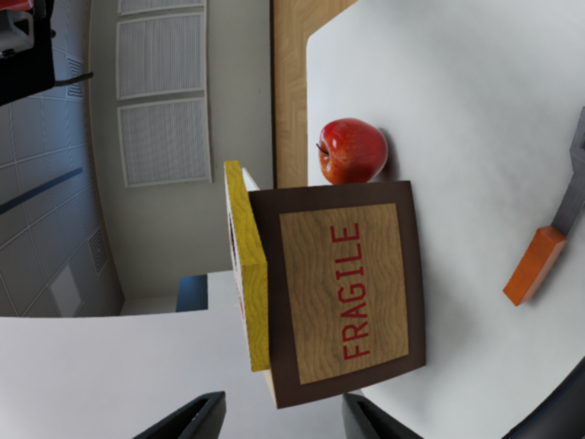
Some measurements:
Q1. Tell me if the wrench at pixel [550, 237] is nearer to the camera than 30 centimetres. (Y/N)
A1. Y.

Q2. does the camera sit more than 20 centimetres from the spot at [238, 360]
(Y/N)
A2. Y.

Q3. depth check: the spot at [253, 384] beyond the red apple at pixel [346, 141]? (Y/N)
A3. Y.

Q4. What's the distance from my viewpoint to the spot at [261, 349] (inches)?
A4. 9

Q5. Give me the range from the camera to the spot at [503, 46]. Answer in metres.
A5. 0.15

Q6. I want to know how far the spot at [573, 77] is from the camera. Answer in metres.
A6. 0.10

